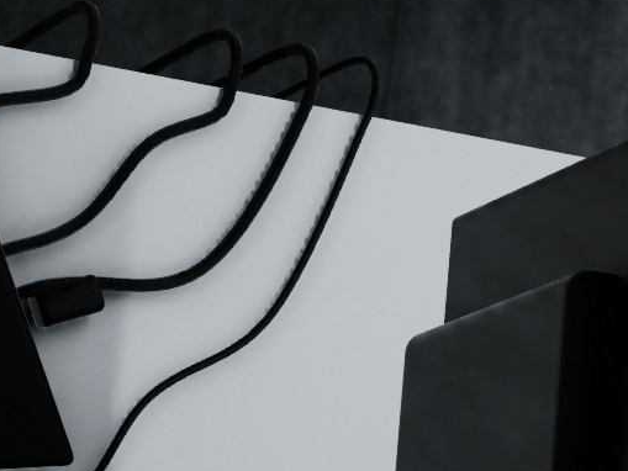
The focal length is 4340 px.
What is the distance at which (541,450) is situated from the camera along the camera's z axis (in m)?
1.490

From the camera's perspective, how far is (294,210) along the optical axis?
1.834 meters

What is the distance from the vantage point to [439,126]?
272.8 cm

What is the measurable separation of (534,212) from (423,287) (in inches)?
10.48

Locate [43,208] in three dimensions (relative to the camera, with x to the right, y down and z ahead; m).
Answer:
(-0.111, -0.011, 1.792)

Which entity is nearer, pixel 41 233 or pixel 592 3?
pixel 41 233

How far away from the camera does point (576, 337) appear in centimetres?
148.0

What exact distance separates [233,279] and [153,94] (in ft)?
0.277

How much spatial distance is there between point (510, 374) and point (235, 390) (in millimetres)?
300

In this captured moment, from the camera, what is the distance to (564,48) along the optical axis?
2769mm

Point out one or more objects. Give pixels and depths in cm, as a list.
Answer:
- monitor (616,382): 148.0 cm

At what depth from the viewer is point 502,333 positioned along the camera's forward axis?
1545mm

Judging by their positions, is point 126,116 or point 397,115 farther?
point 397,115

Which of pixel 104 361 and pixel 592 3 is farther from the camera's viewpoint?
pixel 592 3

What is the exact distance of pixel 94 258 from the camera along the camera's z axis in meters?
1.797

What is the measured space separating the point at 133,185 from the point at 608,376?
0.379 m

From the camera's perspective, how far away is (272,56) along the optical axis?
75.45 inches

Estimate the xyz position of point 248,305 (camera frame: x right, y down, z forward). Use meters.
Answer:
(-0.027, 0.029, 1.821)
